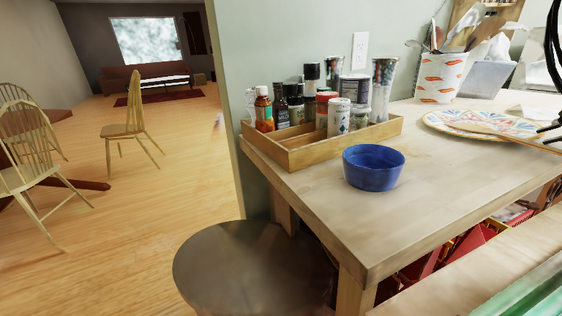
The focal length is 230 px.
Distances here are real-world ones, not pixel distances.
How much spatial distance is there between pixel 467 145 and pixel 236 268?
2.159 ft

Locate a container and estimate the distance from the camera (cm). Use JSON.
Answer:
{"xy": [339, 120], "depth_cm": 51.9}

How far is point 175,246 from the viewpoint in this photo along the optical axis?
1520mm

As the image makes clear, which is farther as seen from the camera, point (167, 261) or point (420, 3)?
point (167, 261)

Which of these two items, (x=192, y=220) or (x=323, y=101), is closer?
(x=323, y=101)

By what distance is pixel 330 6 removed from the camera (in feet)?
2.25

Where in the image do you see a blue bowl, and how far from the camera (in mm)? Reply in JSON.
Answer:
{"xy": [380, 173], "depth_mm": 381}

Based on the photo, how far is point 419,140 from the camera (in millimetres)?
588

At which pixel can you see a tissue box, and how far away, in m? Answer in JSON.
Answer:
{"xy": [485, 84], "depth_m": 0.875}

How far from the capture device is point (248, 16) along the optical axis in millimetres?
599

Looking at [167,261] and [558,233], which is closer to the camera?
[558,233]

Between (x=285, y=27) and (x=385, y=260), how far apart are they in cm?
62.9

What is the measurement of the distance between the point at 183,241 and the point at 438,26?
1.80 m

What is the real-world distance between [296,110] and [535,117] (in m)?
0.71

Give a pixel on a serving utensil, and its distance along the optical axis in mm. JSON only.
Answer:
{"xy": [476, 10], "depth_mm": 819}

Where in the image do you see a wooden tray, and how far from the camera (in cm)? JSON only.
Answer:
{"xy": [289, 145], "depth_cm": 53.3}

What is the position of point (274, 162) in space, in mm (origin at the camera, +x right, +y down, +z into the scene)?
(-16, 9, 530)

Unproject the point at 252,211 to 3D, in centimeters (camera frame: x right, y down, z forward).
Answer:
(-10.5, 19.7, 85.3)

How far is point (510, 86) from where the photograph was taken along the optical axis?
3.832 feet

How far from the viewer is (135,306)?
117.5 cm

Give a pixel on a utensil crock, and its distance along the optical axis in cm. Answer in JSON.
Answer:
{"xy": [434, 80], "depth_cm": 83.3}

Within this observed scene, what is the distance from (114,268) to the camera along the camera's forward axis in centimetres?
139.3

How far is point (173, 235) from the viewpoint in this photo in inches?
63.16
